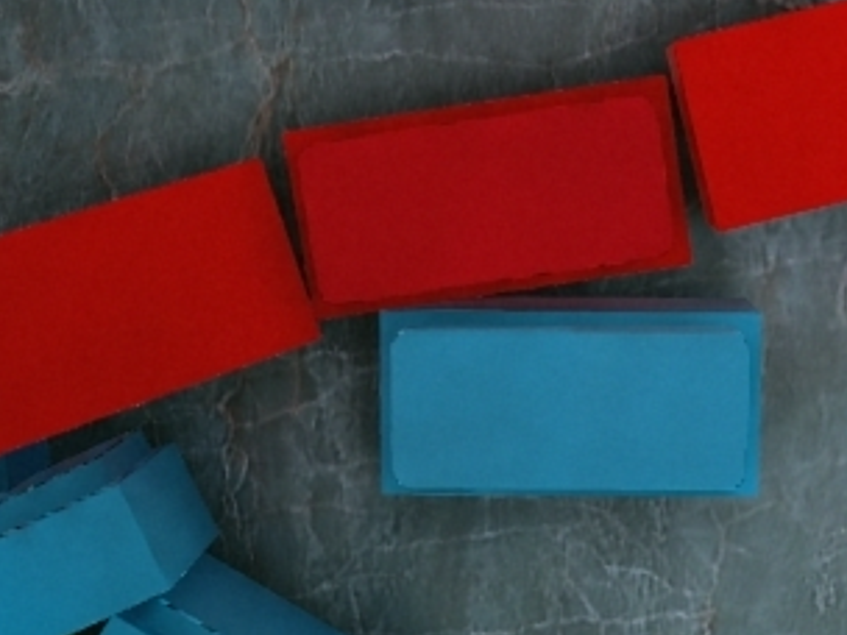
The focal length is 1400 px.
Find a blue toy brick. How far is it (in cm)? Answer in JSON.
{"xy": [477, 399], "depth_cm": 22.9}
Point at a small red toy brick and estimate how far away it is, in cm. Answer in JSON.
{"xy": [762, 137], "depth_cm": 22.5}
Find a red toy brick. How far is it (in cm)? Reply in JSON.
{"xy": [151, 318], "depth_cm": 22.2}
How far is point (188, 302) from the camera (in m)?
0.224
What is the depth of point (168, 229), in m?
0.223
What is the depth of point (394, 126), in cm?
23.0
